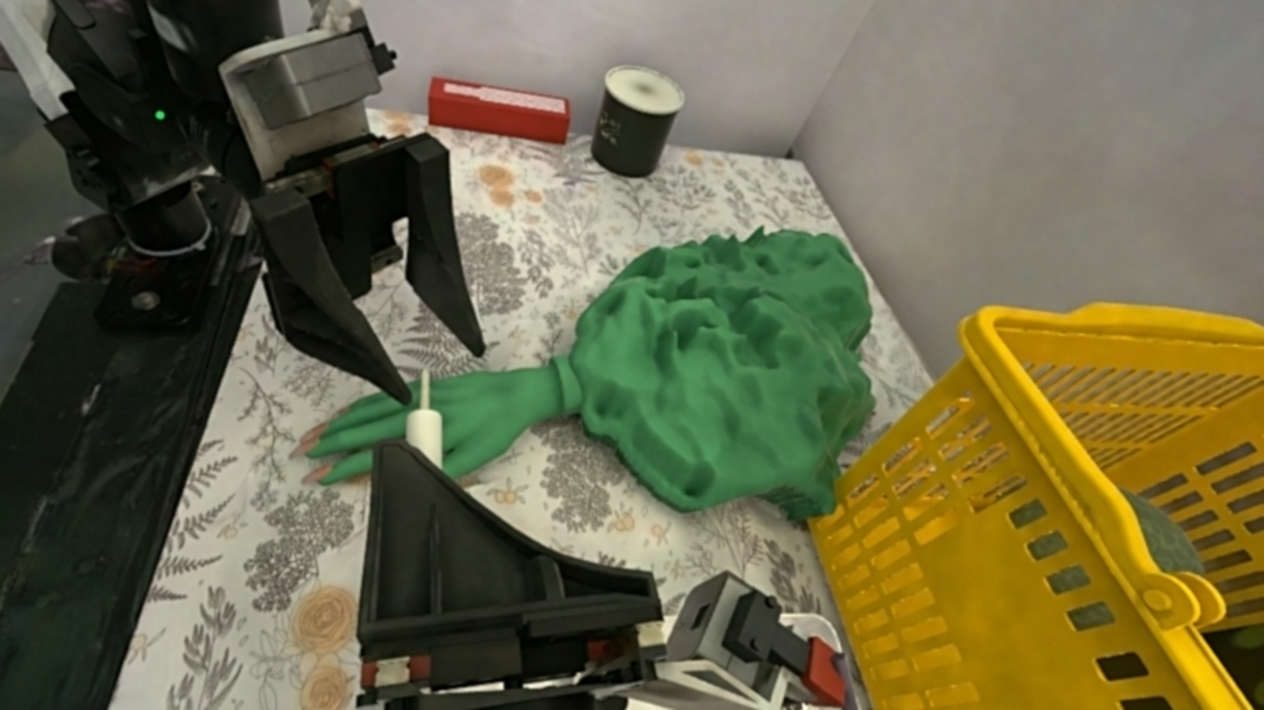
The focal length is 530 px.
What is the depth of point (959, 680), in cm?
30.3
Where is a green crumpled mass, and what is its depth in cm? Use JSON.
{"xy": [771, 329], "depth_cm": 45.1}
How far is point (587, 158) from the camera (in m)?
0.724
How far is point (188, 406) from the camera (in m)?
0.416
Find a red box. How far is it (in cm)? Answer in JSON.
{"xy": [550, 115], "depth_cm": 69.6}
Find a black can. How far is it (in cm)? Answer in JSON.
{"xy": [623, 136], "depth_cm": 67.0}
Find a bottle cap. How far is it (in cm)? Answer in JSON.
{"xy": [426, 427], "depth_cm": 23.5}
